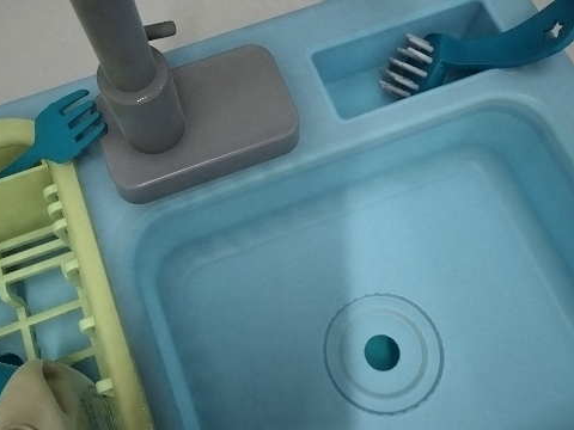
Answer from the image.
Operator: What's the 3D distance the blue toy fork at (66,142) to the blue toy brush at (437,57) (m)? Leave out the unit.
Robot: 0.173
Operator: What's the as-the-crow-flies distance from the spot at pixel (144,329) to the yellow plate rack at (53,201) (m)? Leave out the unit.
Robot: 0.071
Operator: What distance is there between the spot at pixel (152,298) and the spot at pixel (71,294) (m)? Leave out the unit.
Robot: 0.056
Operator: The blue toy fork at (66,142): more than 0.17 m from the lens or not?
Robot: Yes.
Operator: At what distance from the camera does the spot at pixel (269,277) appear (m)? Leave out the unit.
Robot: 0.297
